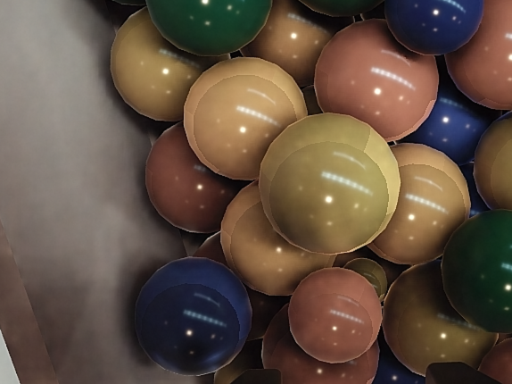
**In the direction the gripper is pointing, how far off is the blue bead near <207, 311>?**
2.3 cm

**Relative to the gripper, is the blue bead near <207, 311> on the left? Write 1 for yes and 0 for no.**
1

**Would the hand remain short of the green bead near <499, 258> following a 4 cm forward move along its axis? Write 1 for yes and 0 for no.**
0

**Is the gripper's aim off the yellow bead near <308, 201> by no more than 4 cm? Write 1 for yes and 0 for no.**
1

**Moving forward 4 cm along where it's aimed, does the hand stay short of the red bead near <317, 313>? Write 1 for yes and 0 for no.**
0

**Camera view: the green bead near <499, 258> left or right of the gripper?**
right

